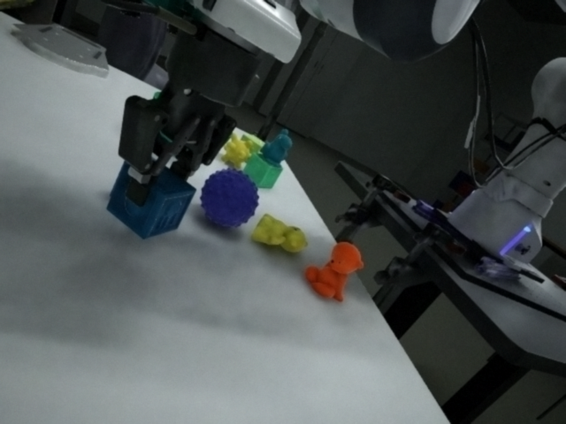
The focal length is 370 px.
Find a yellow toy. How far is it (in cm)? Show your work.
Location: (292, 236)
Edges: (257, 225), (304, 247)
Size in the image = √((304 - 257)² + (247 - 225)²) = 52 px
Physical size ≈ 8.4 cm
Distance from the camera = focal length · physical size / size in the image = 370 · 8.4 / 52 = 59.8 cm
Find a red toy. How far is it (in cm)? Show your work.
Location: (333, 271)
Edges: (319, 294), (349, 243)
Size in the image = √((349 - 319)² + (294 - 243)²) = 59 px
Physical size ≈ 8.4 cm
Distance from the camera = focal length · physical size / size in the image = 370 · 8.4 / 59 = 52.7 cm
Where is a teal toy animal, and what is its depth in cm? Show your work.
Location: (276, 151)
Edges: (268, 163), (284, 130)
Size in the image = √((284 - 268)² + (163 - 130)²) = 37 px
Physical size ≈ 7.6 cm
Distance from the camera = focal length · physical size / size in the image = 370 · 7.6 / 37 = 76.0 cm
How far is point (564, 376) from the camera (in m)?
0.549
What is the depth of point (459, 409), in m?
1.226
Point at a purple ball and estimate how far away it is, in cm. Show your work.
Location: (237, 196)
Edges: (226, 169), (233, 225)
Size in the image = √((233 - 226)² + (225 - 169)²) = 56 px
Physical size ≈ 8.0 cm
Distance from the camera = focal length · physical size / size in the image = 370 · 8.0 / 56 = 52.9 cm
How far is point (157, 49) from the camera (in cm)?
169.2
